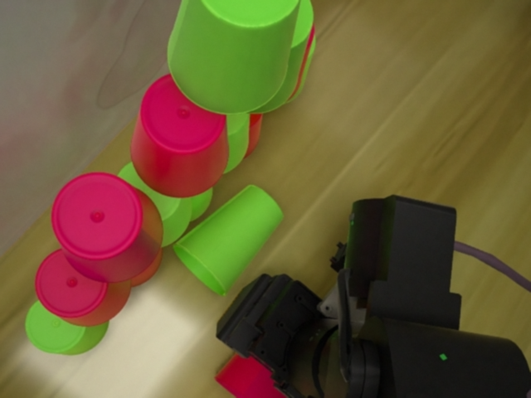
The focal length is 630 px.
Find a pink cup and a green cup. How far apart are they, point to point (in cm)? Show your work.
Pink cup: at (93, 236), depth ≈ 29.4 cm
Green cup: at (248, 227), depth ≈ 51.2 cm
Gap in the image plane ≈ 6.7 cm
Depth gap = 51.2 - 29.4 = 21.8 cm
Total distance = √(gap in the image plane² + depth gap²) = √(6.7² + 21.8²) = 22.8 cm
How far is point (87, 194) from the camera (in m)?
0.297
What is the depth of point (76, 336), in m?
0.446
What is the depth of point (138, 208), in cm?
29.9
